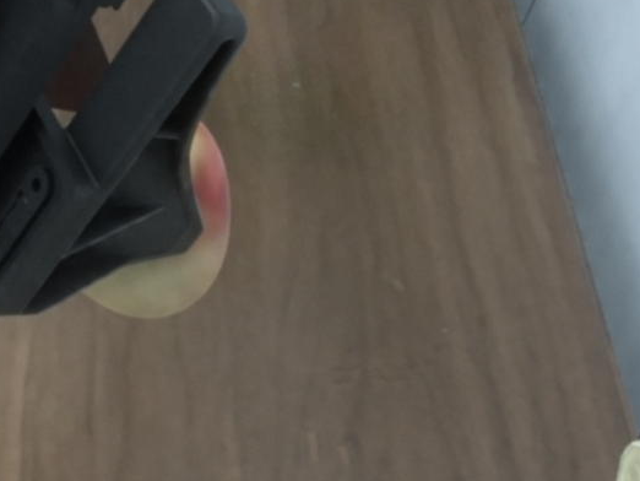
Depth estimate for the surface at <58, 231>, please. About 244 mm
whether the surface at <575, 23> is farther from the viewer than the surface at <171, 411>
True or false? True
The surface at <87, 215> and the surface at <569, 253>: how much farther off is the second one? About 406 mm
the surface at <516, 142> further from lens than the surface at <37, 274>
True or false? True
Between the surface at <575, 23> and the surface at <87, 215>, how far is it? About 704 mm
